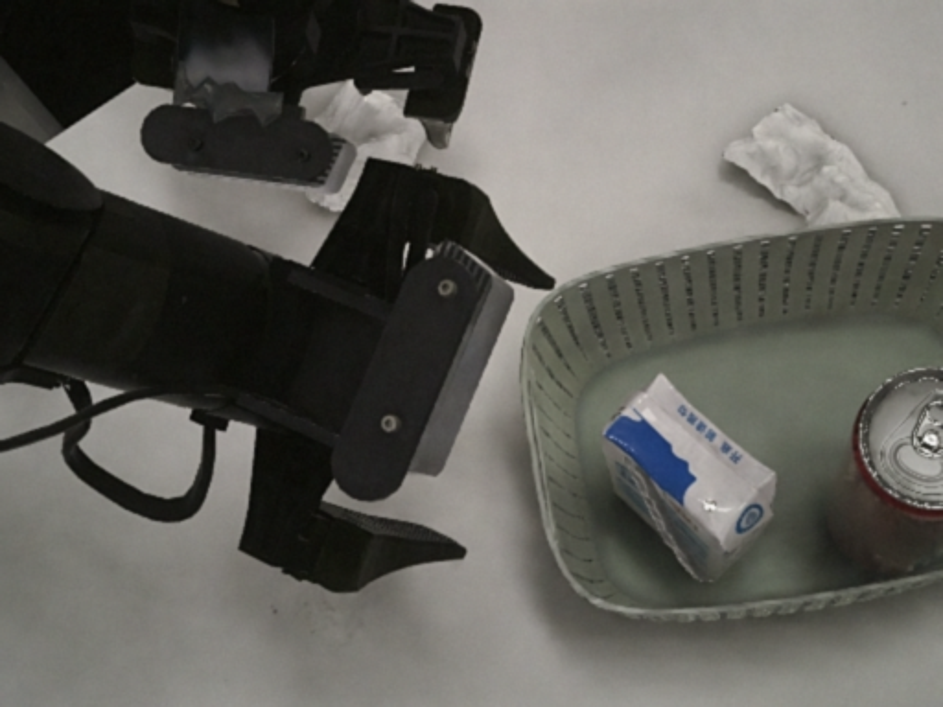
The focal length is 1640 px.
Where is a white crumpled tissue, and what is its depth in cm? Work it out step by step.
Position in the image: (829, 162)
Edges: (793, 205), (843, 143)
Apparent size = √((843 - 793)² + (205 - 143)²) = 80 px
True size ≈ 3.8 cm
Distance = focal length × true size / apparent size = 1640 × 3.8 / 80 = 77.9 cm
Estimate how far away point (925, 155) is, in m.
0.797
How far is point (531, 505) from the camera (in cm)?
77.2
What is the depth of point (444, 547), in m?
0.610
